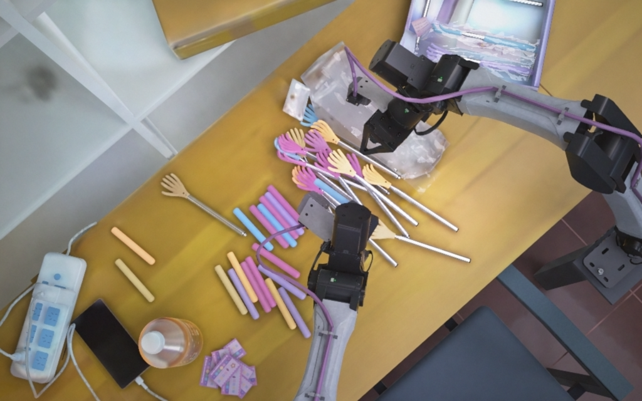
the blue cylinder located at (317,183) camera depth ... 1.39 meters.
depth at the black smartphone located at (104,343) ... 1.47 meters.
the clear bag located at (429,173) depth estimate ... 1.47 meters.
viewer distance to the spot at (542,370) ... 1.69 meters.
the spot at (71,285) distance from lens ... 1.48 meters.
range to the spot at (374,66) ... 1.19 meters.
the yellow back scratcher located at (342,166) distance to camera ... 1.47 meters.
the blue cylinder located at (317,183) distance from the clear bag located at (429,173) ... 0.23 meters.
